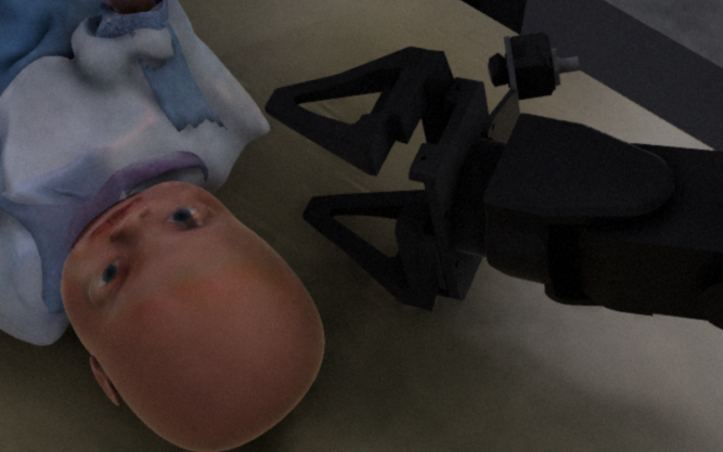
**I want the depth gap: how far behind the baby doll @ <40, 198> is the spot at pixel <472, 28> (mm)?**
By about 153 millimetres.

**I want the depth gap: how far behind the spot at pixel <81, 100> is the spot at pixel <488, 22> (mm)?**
By about 135 millimetres.

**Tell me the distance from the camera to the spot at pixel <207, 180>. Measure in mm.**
687 millimetres or so.

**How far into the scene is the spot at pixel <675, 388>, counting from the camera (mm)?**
That's 694 millimetres.

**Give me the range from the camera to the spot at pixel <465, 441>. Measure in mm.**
About 678 millimetres from the camera.

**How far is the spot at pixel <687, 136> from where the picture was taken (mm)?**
About 777 millimetres.

